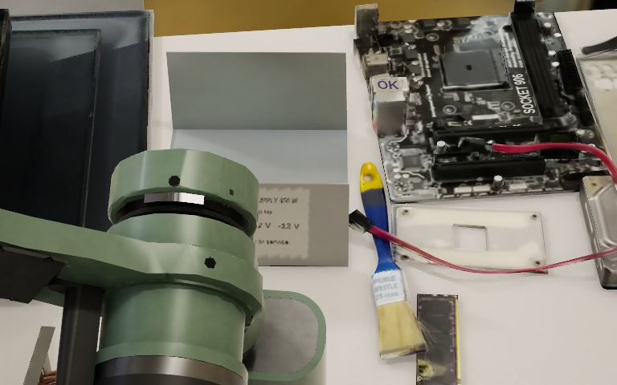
depth from camera for the red data cable at (357, 217) Answer: 103.6 centimetres
Measure how far point (596, 151) and the red data cable at (357, 217) are from each other. Answer: 19.3 centimetres
Check if point (136, 127) is closer to camera than point (219, 266). Reply YES or NO. Answer: NO
